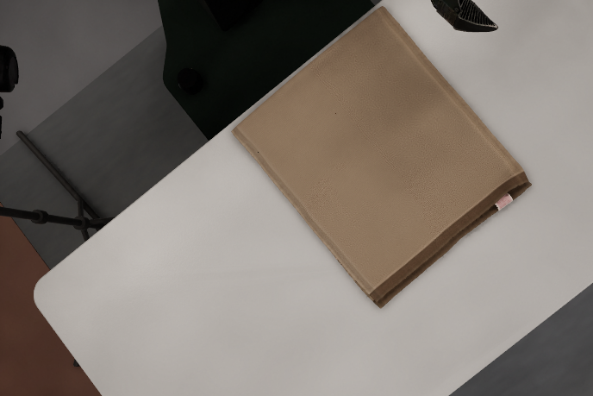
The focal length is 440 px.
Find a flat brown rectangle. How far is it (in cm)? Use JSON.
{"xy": [401, 149], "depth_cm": 73.3}
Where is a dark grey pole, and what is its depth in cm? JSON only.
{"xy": [84, 223], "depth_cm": 140.2}
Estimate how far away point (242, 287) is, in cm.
75.0
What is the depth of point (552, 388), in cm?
148.7
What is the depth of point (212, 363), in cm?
74.8
